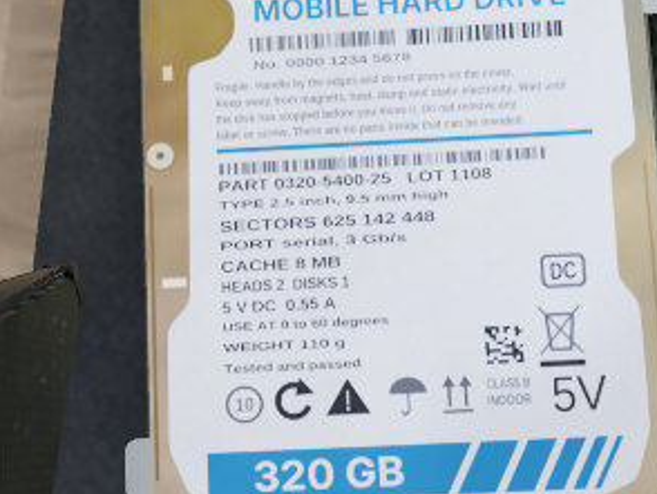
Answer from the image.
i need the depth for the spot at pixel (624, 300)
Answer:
12.2 centimeters.
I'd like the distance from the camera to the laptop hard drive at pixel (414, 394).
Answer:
12.0 centimeters.
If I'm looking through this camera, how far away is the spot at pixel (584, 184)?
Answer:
12.5 centimeters.
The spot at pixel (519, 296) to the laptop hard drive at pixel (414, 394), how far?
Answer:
1.9 centimeters.
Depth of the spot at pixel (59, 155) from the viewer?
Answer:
13.8 centimeters.
